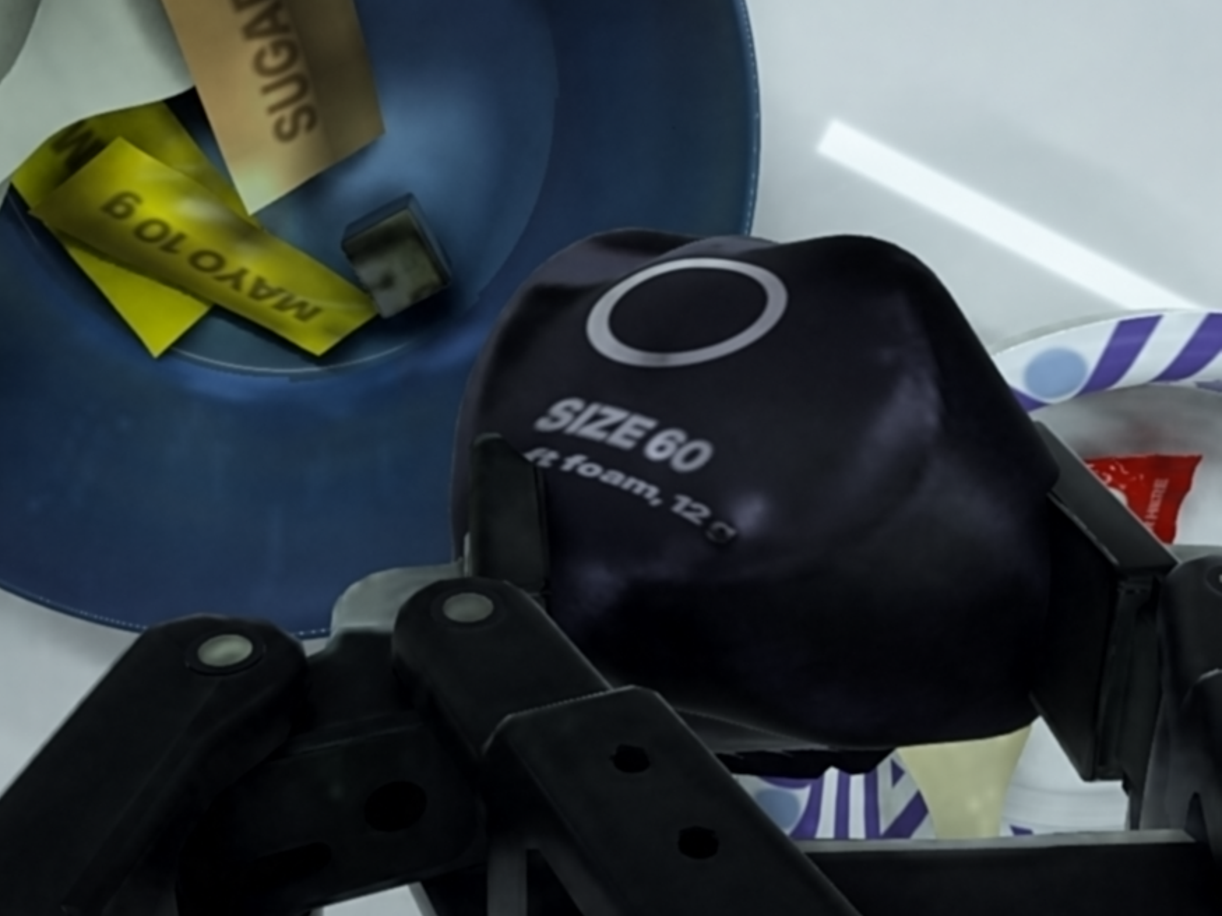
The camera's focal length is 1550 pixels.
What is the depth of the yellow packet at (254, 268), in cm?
30.6
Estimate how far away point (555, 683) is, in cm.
11.2
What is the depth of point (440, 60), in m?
0.308
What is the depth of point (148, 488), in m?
0.301
